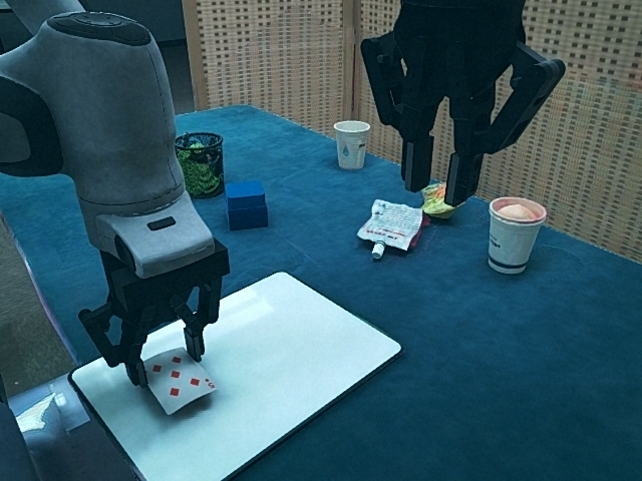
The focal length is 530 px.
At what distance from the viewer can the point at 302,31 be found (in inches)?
59.28

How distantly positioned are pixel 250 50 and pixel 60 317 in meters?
1.029

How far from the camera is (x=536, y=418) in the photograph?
52.4 centimetres

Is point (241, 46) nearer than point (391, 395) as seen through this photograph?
No

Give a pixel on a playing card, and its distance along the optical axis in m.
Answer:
(167,383), 0.534 m

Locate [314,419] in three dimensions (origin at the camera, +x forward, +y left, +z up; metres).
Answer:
(0.521, 0.006, -0.177)

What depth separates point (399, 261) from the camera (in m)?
0.781

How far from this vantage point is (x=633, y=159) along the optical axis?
102.4cm

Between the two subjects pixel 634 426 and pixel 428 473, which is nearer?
pixel 428 473

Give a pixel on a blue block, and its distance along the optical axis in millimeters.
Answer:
(250, 206), 849 millimeters

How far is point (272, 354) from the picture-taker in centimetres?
59.9

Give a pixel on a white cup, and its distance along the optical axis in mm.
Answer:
[357,133], 1043 mm

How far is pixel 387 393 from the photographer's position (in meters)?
0.554

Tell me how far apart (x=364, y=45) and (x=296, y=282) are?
418 millimetres

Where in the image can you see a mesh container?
(212, 146)

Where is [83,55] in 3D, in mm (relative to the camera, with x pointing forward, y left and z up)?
(362, 163, 127)

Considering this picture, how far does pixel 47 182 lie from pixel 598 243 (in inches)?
45.01

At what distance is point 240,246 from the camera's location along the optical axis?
2.690 feet

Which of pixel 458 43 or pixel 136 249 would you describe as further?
pixel 136 249

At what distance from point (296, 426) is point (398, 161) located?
3.875 feet

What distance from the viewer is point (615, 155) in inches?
41.33
